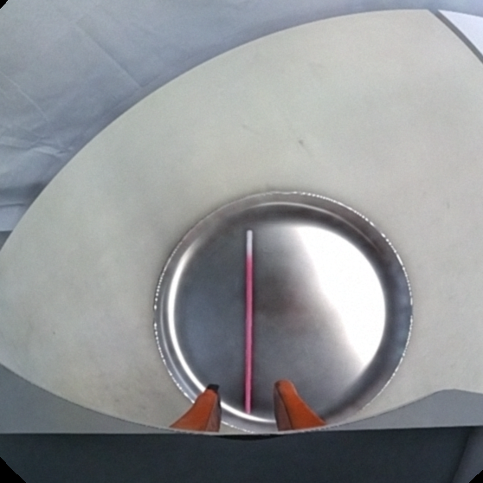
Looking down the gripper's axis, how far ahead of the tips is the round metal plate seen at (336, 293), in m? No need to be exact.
0.09 metres
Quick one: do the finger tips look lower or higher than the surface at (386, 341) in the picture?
lower
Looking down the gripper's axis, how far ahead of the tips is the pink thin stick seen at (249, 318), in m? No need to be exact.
0.10 metres
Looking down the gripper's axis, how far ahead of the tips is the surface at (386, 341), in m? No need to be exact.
0.07 metres
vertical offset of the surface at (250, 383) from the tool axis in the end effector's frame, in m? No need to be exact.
0.07 metres down
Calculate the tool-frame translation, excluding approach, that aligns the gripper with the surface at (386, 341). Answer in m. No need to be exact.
0.14 metres to the right; 0.02 metres down
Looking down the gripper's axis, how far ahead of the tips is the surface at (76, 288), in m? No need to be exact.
0.14 metres
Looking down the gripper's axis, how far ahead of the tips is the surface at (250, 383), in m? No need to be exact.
0.09 metres
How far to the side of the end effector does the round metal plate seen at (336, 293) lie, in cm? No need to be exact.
8 centimetres to the right
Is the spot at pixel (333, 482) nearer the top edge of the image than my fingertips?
no
